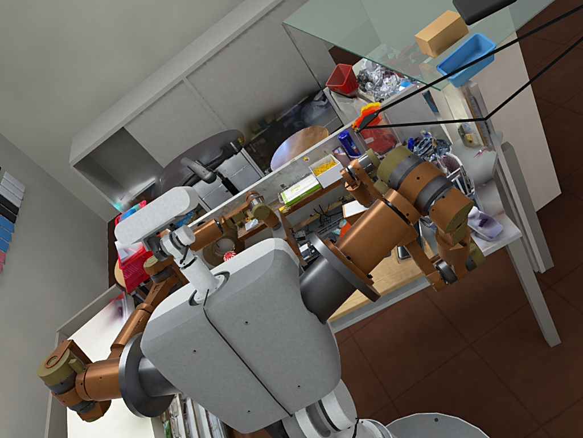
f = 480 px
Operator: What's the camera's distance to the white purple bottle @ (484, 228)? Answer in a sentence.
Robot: I'd say 4.4 feet.
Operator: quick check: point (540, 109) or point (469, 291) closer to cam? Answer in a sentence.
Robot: Point (469, 291) is the nearer one.
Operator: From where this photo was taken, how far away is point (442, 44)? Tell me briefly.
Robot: Somewhere near 5.3 feet.
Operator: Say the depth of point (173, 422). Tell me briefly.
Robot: Around 7.0 feet.
